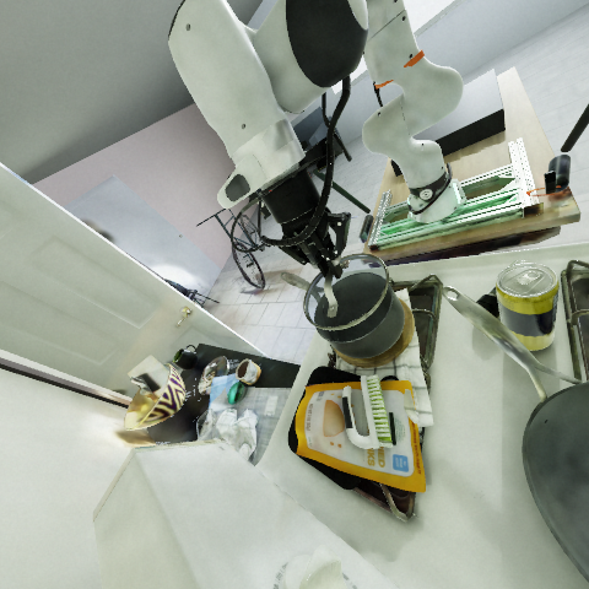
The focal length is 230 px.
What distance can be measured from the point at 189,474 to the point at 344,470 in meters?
0.223

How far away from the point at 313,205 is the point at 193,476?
15.31 inches

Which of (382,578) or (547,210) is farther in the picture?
(547,210)

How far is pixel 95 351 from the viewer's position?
4.344 ft

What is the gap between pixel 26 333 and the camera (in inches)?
45.84

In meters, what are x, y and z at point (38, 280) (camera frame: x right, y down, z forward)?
(-1.246, -0.070, 1.107)

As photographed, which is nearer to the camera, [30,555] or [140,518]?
[140,518]

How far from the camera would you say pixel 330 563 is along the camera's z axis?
18.0 centimetres

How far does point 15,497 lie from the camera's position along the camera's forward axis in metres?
0.465

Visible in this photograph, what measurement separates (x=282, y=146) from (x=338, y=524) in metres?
0.541

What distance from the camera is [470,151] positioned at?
3.210ft

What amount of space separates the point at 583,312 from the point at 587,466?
0.197m

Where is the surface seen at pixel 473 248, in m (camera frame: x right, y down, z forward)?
(0.607, -0.157, 0.765)

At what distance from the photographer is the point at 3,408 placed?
774mm

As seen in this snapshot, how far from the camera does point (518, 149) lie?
79.4 centimetres

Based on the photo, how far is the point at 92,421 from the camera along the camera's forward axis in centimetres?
101.1

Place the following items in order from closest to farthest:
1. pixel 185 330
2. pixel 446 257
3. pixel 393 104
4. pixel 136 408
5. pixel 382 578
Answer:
pixel 382 578 → pixel 393 104 → pixel 446 257 → pixel 136 408 → pixel 185 330
